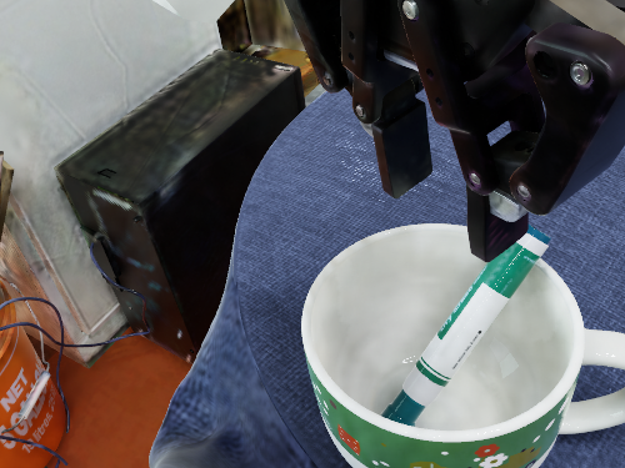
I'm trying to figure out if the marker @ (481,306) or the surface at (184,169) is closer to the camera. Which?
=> marker @ (481,306)
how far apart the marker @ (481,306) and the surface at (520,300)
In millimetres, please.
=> 41
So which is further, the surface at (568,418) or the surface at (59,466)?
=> surface at (59,466)
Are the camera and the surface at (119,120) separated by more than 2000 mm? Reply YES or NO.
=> NO
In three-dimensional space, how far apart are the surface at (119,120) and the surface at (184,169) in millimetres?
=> 214
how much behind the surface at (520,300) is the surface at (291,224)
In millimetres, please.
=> 148
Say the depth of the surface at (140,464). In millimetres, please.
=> 1146
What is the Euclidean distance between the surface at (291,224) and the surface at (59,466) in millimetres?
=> 931
